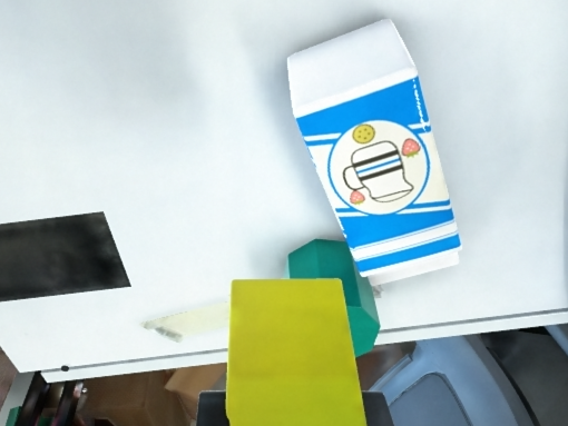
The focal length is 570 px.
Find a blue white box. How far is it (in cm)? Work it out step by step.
Location: (331, 92)
Edges: (316, 169), (434, 138)
Size in the image = √((434 − 316)² + (169 − 138)²) = 122 px
True size ≈ 3.8 cm
Distance = focal length × true size ÷ size in the image = 570 × 3.8 ÷ 122 = 17.8 cm
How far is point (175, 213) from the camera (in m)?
0.252
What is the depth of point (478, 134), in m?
0.225
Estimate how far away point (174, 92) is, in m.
0.215
